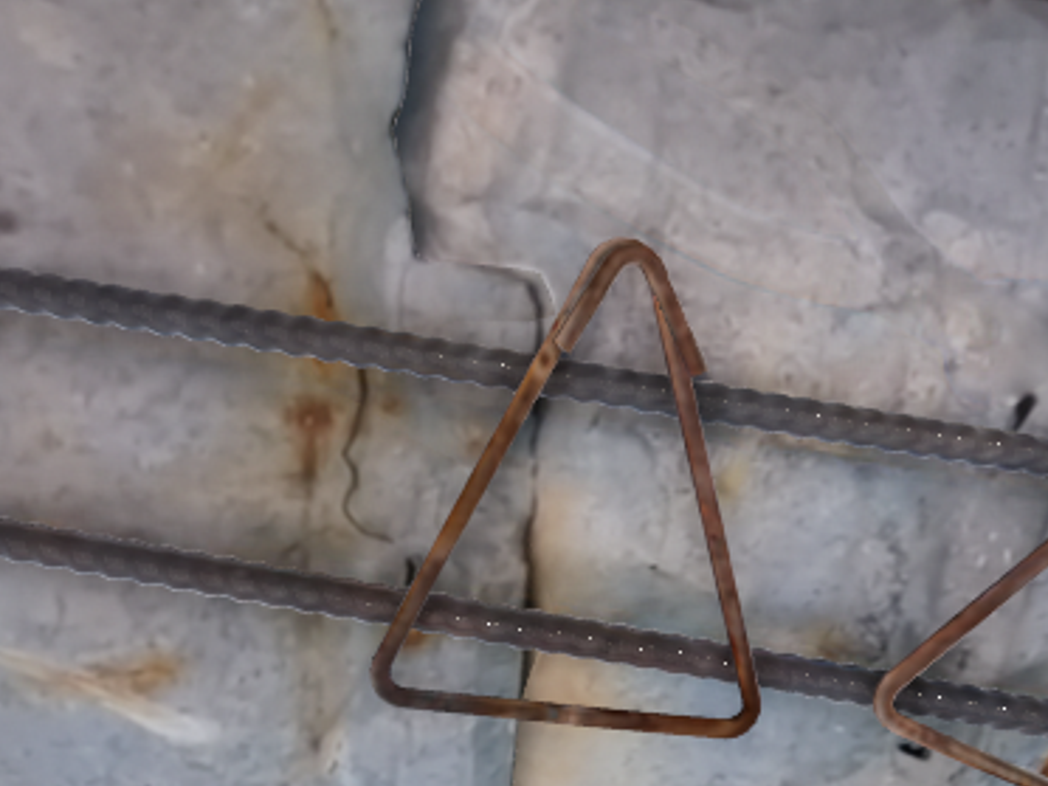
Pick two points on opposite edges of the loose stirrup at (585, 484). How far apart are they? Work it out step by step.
True span: about 13.0 cm
Endpoints: (561, 723), (610, 240)
Apparent span = sqrt((610 - 561)^2 + (723 - 240)^2) = 485 px
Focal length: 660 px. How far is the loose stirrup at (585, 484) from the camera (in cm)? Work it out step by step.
Depth = focal length * true span / apparent span = 660 * 13.0 / 485 = 17.7 cm
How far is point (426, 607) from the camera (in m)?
0.18
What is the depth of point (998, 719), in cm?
19.2
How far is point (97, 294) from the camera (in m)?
0.17
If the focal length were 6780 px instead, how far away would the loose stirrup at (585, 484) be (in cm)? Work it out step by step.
Depth = focal length * true span / apparent span = 6780 * 13.0 / 485 = 181.7 cm
